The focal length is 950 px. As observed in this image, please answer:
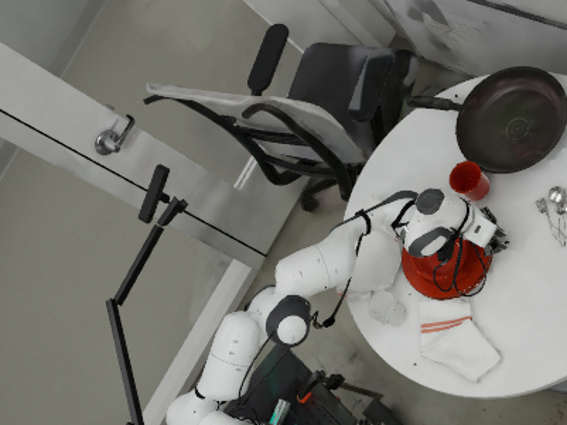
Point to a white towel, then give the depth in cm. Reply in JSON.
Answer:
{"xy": [468, 346], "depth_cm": 242.3}

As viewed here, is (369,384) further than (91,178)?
Yes

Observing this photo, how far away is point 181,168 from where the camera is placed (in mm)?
3361

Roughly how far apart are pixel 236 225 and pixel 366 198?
0.985 meters

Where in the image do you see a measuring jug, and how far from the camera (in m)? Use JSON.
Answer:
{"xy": [378, 311], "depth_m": 2.583}

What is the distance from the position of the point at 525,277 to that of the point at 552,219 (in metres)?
0.166

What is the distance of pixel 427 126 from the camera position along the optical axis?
2.754 meters

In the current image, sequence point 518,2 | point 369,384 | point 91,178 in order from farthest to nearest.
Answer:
point 369,384 > point 91,178 > point 518,2

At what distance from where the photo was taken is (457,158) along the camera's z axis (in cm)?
266.2

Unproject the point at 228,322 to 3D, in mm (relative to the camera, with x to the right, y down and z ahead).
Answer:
(-127, 255, 2203)

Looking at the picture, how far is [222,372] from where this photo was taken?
2.196 meters

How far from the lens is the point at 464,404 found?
3.184 metres

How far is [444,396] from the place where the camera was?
3.234m

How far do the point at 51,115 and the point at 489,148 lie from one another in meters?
1.315

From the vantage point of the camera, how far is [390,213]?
7.637 ft

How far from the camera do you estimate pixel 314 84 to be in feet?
11.104

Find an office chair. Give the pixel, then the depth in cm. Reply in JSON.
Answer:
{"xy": [325, 122], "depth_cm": 289.7}

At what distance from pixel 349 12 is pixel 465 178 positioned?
1.277m

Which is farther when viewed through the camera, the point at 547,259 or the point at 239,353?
the point at 547,259

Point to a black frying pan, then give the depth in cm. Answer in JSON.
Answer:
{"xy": [525, 127], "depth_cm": 257.3}

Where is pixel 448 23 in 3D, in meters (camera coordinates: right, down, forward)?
(0.574, -0.657, 3.300)

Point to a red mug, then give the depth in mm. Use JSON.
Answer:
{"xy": [461, 178], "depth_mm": 2597}
